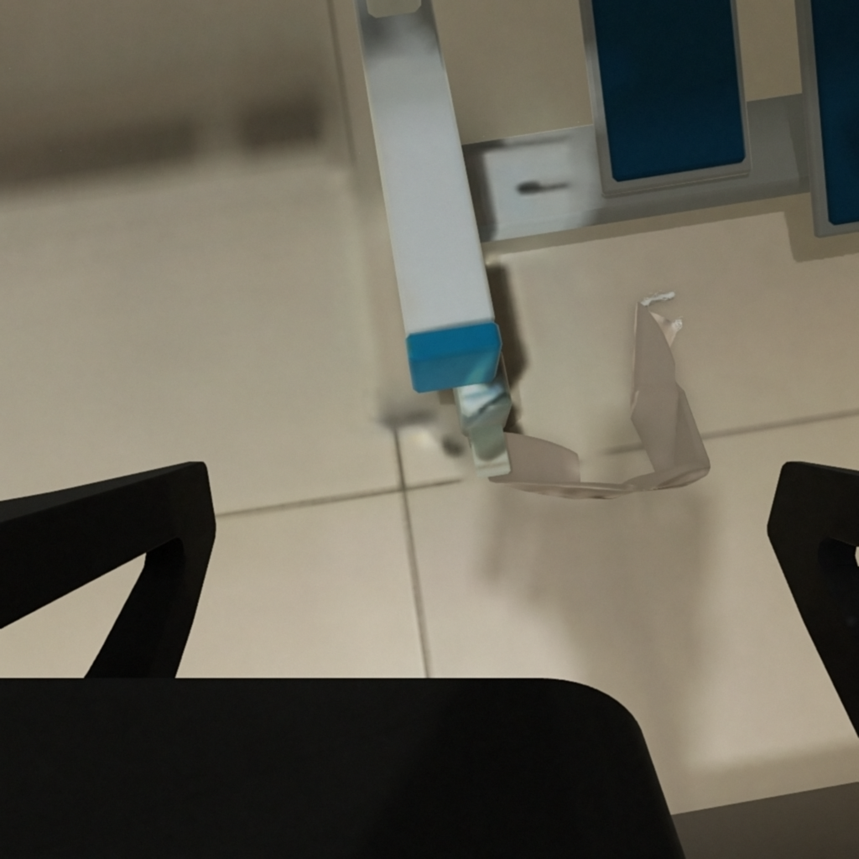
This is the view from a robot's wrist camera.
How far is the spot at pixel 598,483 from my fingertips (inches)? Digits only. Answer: 13.8
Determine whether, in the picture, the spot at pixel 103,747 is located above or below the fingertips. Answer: Below
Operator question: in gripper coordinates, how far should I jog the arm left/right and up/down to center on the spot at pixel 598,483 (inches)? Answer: right: 4.0, down: 6.5
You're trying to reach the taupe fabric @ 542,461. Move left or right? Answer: right
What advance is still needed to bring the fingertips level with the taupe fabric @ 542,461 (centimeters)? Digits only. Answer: 35.0
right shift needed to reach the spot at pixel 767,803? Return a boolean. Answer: True
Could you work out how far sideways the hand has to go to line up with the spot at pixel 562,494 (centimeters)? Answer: right: 8.4
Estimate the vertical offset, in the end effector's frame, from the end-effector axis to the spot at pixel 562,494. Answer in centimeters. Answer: down: 18.7
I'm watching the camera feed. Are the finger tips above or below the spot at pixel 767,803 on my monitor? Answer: Above
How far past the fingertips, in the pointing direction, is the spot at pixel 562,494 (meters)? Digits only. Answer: 0.316
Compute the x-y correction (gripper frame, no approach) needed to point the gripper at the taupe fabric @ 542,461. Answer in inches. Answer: right: 2.9, down: 7.0
